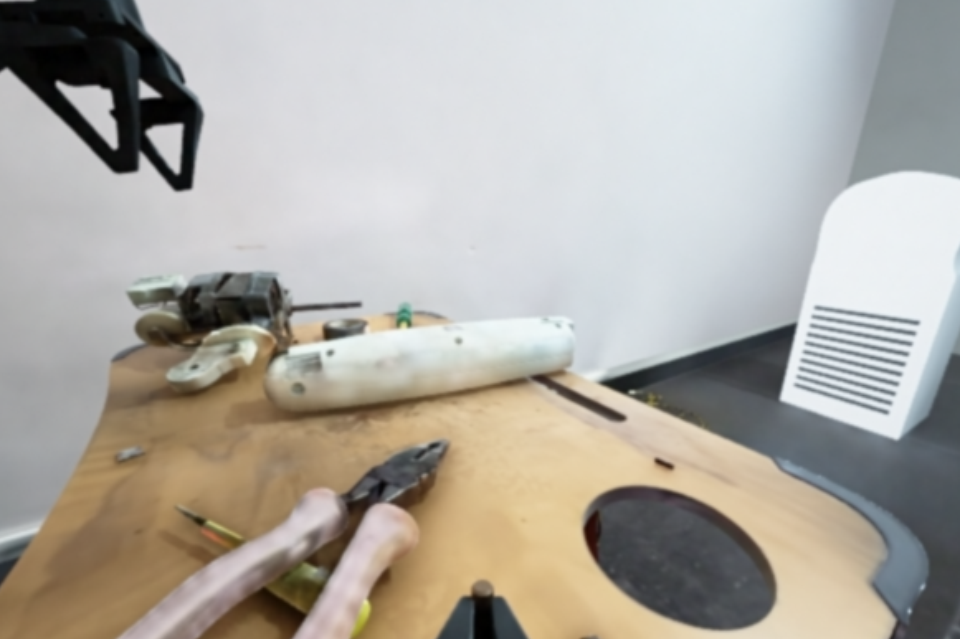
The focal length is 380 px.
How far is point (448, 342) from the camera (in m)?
0.322
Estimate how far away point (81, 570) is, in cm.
16.0
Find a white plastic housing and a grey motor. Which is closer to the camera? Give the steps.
White plastic housing: at (379, 360), depth ≈ 29.7 cm
Grey motor: at (237, 317), depth ≈ 39.7 cm
Compare the depths: 29.7 < 39.7
Closer to the camera: white plastic housing
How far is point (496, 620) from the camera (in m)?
0.078
